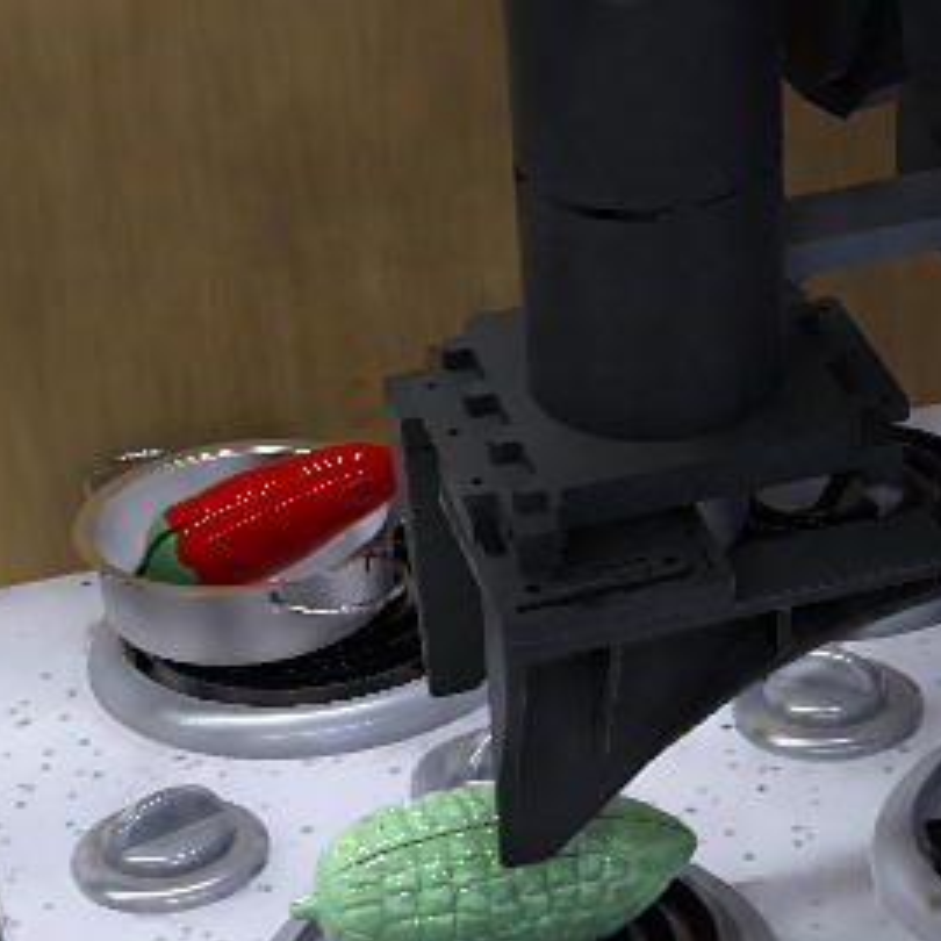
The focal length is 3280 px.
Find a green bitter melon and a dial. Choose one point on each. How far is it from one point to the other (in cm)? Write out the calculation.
Green bitter melon: pixel (433, 883), depth ≈ 75.1 cm
Dial: pixel (179, 834), depth ≈ 85.4 cm
Offset across the image ≈ 6.7 cm
Depth offset = 85.4 − 75.1 = 10.3 cm
Distance = √(offset across the image² + depth offset²) = √(6.7² + 10.3²) = 12.3 cm
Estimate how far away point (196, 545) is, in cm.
92.2
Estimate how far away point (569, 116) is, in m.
0.656
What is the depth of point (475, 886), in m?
0.752
